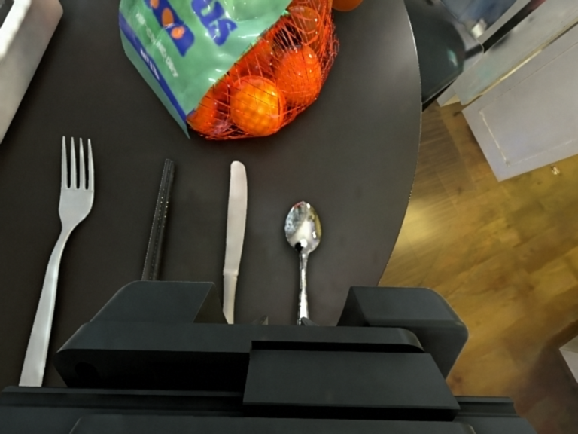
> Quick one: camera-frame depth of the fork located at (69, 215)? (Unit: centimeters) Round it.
I'd say 19 cm.
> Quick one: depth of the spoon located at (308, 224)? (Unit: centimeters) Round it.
I'd say 22 cm.
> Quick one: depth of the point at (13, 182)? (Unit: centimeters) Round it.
I'd say 19 cm.
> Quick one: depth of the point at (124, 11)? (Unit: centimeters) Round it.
I'd say 18 cm.
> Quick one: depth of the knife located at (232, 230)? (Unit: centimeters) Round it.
I'd say 21 cm.
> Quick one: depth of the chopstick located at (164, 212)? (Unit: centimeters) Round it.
I'd say 20 cm.
